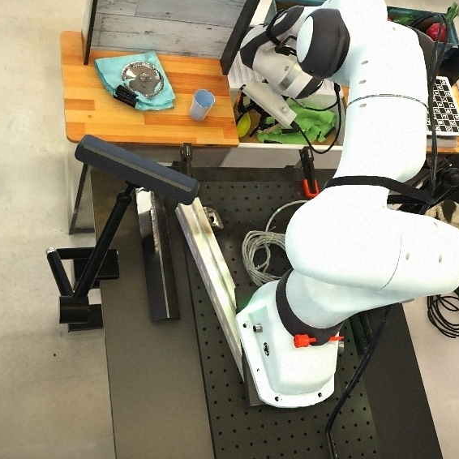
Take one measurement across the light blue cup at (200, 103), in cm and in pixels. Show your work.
True size: about 7.5 cm
Endpoints: (193, 119), (208, 90)
Apparent size = sqrt((208 - 193)^2 + (119 - 90)^2) = 33 px
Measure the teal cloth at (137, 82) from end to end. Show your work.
True size: about 14.8 cm
Endpoints: (105, 87), (167, 79)
Apparent size = sqrt((167 - 105)^2 + (87 - 79)^2) = 63 px
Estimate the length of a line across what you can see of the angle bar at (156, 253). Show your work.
True size: about 5.3 cm
Endpoints: (142, 255), (171, 252)
Apparent size = sqrt((171 - 142)^2 + (255 - 252)^2) = 29 px
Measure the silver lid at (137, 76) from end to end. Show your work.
True size: about 9.9 cm
Endpoints: (123, 70), (163, 87)
Apparent size = sqrt((163 - 123)^2 + (87 - 70)^2) = 43 px
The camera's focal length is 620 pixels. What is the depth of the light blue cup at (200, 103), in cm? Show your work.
Depth = focal length * true size / apparent size = 620 * 7.5 / 33 = 140.9 cm
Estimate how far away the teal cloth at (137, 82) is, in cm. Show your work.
Depth = focal length * true size / apparent size = 620 * 14.8 / 63 = 145.7 cm
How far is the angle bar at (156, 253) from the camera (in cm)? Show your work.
Depth = focal length * true size / apparent size = 620 * 5.3 / 29 = 113.3 cm
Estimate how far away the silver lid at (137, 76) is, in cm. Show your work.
Depth = focal length * true size / apparent size = 620 * 9.9 / 43 = 142.7 cm
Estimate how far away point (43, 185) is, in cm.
188.8
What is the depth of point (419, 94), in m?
0.826
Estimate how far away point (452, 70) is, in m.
1.786
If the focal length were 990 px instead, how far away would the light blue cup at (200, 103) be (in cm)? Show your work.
Depth = focal length * true size / apparent size = 990 * 7.5 / 33 = 225.0 cm
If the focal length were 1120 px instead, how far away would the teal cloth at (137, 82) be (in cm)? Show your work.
Depth = focal length * true size / apparent size = 1120 * 14.8 / 63 = 263.1 cm
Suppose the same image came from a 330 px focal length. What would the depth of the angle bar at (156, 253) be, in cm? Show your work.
Depth = focal length * true size / apparent size = 330 * 5.3 / 29 = 60.3 cm
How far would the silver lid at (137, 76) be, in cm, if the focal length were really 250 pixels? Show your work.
Depth = focal length * true size / apparent size = 250 * 9.9 / 43 = 57.6 cm
